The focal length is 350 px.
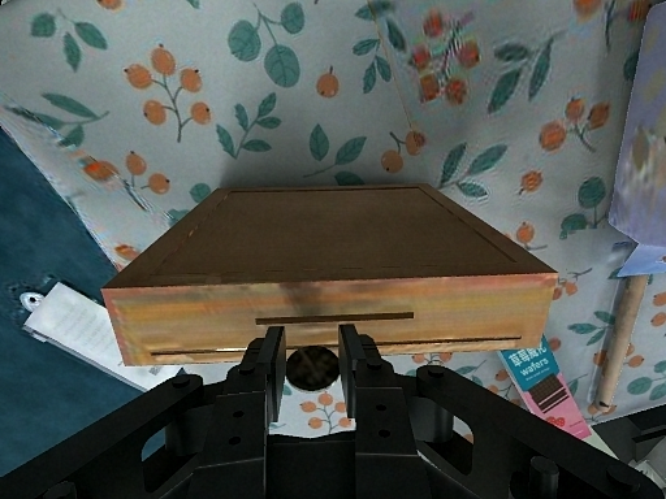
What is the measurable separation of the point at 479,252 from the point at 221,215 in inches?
7.51

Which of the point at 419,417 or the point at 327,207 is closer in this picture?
the point at 419,417

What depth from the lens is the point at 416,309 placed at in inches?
6.94

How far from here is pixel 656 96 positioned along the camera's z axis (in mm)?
317

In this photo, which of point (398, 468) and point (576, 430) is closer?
point (398, 468)

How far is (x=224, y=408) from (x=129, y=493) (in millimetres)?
30

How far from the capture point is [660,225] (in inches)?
13.31

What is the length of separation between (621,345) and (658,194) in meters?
0.216

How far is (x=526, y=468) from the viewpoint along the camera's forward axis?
0.078 m

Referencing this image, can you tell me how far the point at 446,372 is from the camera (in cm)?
10.9

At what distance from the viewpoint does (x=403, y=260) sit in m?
0.194

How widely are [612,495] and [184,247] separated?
21.2 cm

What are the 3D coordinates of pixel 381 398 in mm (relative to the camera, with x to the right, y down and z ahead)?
(12, 37, 87)

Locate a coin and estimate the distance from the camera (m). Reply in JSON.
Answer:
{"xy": [316, 361], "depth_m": 0.161}

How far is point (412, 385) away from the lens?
111 mm

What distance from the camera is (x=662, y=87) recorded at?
1.015ft

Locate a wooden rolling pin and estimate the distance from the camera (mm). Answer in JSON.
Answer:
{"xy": [623, 333], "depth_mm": 441}

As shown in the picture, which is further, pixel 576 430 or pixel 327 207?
pixel 576 430

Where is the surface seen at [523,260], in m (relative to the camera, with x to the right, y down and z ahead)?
(0.101, 0.006, 0.187)
